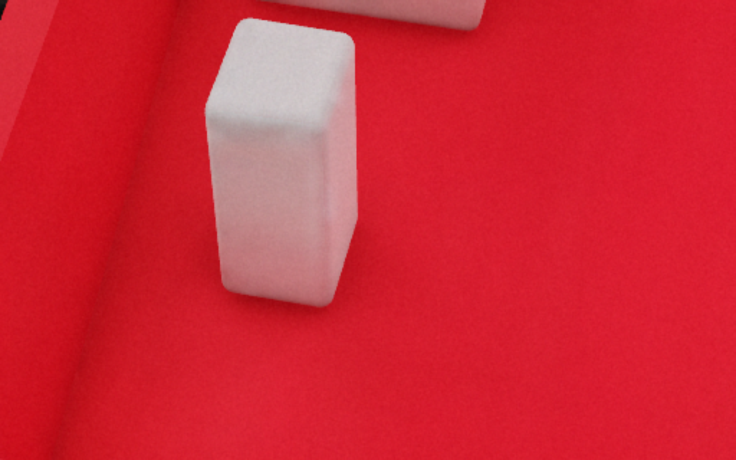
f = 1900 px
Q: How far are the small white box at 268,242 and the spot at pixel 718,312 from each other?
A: 9.8 centimeters
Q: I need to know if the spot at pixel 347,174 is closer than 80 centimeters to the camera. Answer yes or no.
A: Yes
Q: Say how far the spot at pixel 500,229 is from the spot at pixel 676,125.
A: Approximately 5.4 centimeters.
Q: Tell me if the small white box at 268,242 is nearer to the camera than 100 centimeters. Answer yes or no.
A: Yes
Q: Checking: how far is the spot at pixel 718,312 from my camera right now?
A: About 41.0 centimeters.
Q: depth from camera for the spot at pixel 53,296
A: Approximately 39.8 centimeters.
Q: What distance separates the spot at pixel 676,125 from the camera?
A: I'd estimate 44.8 centimeters.
